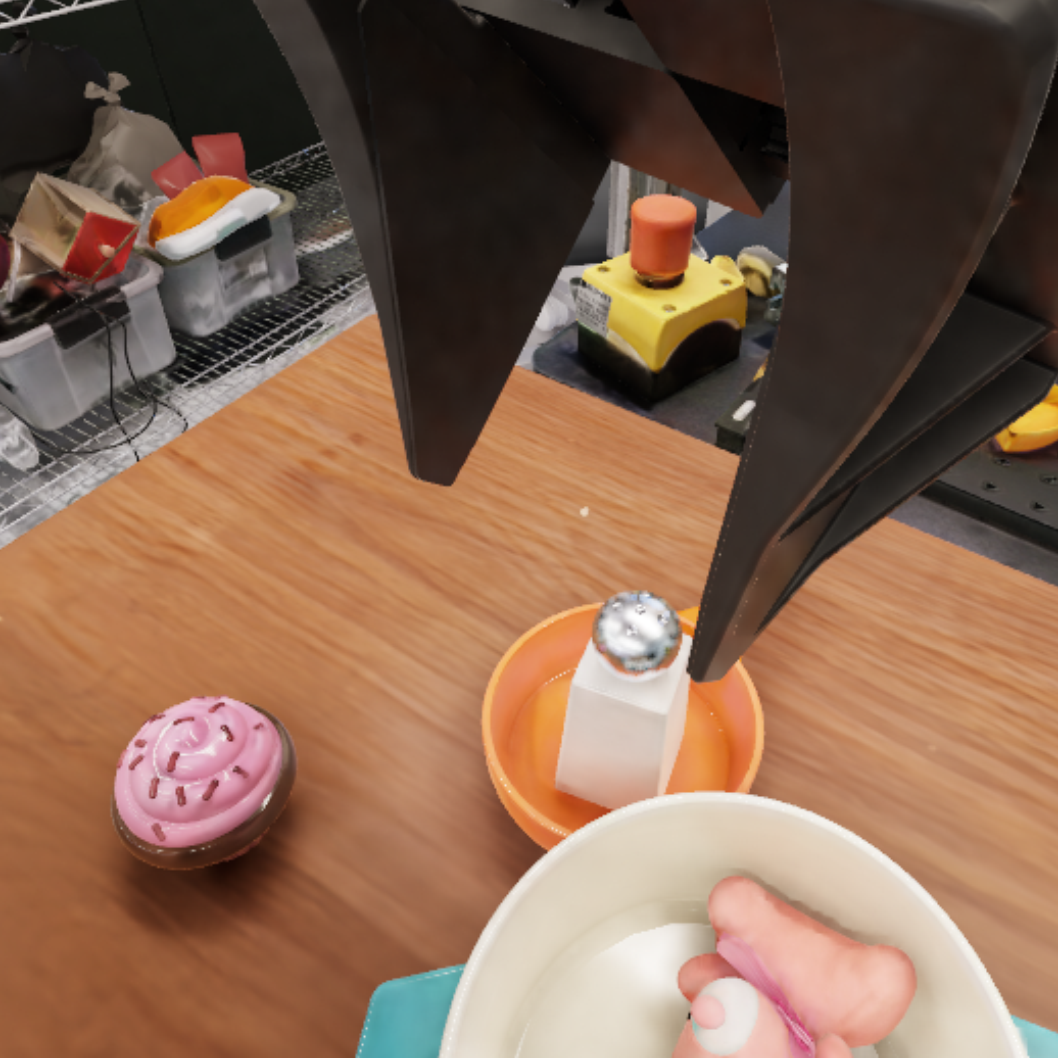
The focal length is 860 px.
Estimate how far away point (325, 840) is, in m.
0.271
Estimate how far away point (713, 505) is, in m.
0.388
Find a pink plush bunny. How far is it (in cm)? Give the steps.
Pixel: (789, 1001)
Opposite edges: (680, 967), (914, 967)
Apparent span = 914 - 680 = 234 px
Actual span ≈ 5.9 cm
Depth = focal length * actual span / apparent span = 860 * 5.9 / 234 = 21.7 cm
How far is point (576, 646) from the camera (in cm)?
31.3
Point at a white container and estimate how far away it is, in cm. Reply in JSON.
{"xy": [626, 646], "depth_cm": 23.1}
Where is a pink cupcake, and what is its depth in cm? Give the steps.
Pixel: (211, 773)
Opposite edges: (135, 735), (267, 831)
Apparent span = sqrt((267 - 135)^2 + (831 - 735)^2) = 163 px
Actual span ≈ 4.7 cm
Depth = focal length * actual span / apparent span = 860 * 4.7 / 163 = 24.8 cm
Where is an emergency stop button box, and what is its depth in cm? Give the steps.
Pixel: (656, 346)
Opposite edges: (610, 259), (739, 353)
Apparent span = sqrt((739 - 610)^2 + (353 - 259)^2) = 160 px
Actual span ≈ 10.0 cm
Depth = focal length * actual span / apparent span = 860 * 10.0 / 160 = 53.8 cm
